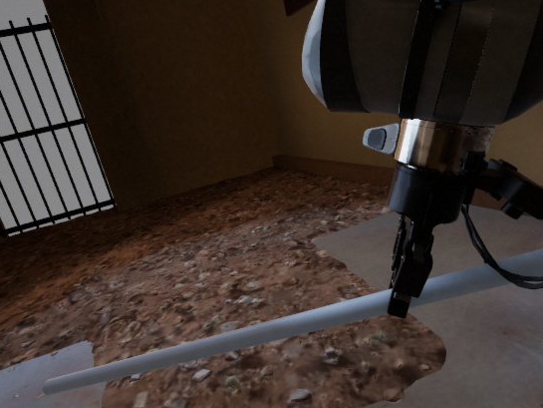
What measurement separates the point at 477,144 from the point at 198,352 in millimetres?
447

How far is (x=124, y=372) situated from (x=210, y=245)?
973 millimetres

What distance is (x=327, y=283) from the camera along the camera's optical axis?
1.038 metres

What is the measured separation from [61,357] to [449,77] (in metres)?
1.159

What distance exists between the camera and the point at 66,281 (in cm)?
151.6

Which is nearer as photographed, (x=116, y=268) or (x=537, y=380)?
(x=537, y=380)

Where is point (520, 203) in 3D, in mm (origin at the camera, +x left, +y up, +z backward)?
(-222, 1, -331)

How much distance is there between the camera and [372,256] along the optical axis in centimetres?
114.4

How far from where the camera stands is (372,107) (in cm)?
29.9

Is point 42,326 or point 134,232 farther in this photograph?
point 134,232

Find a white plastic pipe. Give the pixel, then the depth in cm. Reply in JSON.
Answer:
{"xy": [213, 344], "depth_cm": 52.8}

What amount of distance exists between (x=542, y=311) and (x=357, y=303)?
21.54 inches

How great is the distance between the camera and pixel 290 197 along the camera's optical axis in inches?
79.67

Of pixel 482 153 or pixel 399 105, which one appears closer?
pixel 399 105

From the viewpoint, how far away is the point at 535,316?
0.750 meters

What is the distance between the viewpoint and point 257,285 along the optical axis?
1120 mm

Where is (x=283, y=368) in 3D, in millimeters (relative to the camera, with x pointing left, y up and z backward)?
(-24, -342, -766)

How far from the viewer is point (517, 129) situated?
1.184 meters
